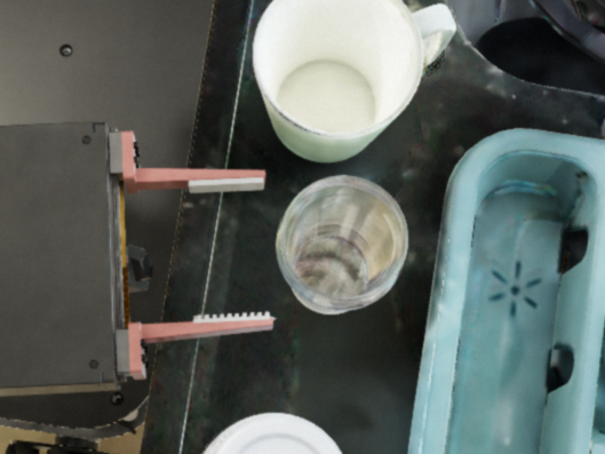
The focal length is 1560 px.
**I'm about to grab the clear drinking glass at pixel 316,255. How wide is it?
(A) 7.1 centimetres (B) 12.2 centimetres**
A

